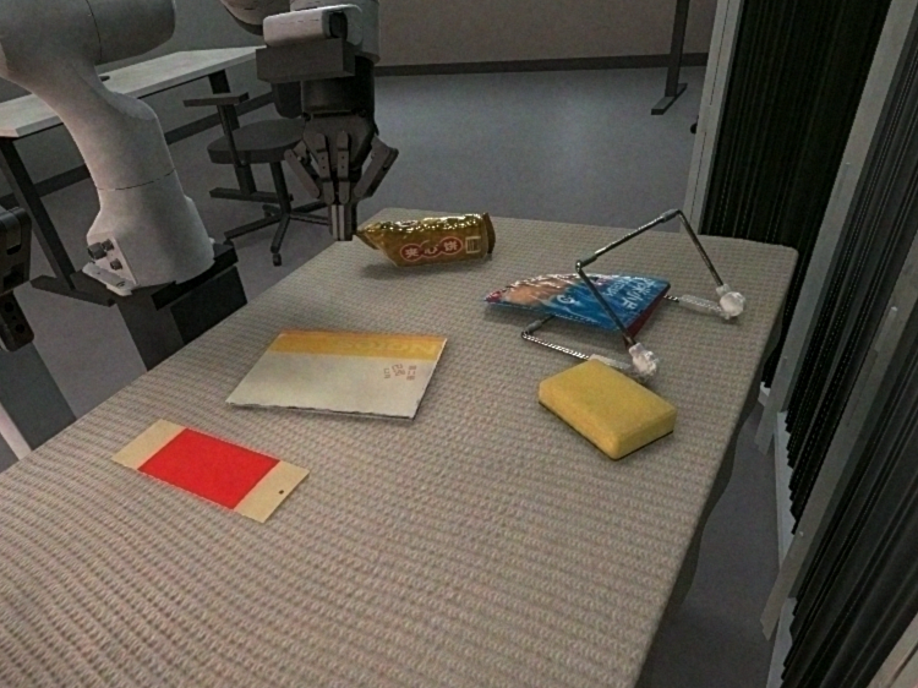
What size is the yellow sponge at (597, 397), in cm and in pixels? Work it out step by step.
Real size ≈ 10.8 cm
Edges: (563, 371), (654, 441)
Apparent size = sqrt((654 - 563)^2 + (441 - 371)^2) = 115 px
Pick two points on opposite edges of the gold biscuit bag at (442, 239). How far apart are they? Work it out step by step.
Real size ≈ 18.2 cm
Edges: (369, 246), (495, 235)
Apparent size = sqrt((495 - 369)^2 + (246 - 235)^2) = 126 px
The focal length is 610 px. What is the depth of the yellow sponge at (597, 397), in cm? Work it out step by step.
Distance from the camera = focal length * real size / apparent size = 610 * 10.8 / 115 = 57.3 cm
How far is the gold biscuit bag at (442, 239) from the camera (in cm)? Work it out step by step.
Distance from the camera = focal length * real size / apparent size = 610 * 18.2 / 126 = 88.1 cm
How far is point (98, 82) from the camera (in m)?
0.75
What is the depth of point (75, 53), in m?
0.72
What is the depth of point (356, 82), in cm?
59.7
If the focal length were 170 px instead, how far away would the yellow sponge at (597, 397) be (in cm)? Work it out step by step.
Distance from the camera = focal length * real size / apparent size = 170 * 10.8 / 115 = 16.0 cm
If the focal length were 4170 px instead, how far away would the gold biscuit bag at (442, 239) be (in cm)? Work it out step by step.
Distance from the camera = focal length * real size / apparent size = 4170 * 18.2 / 126 = 602.3 cm
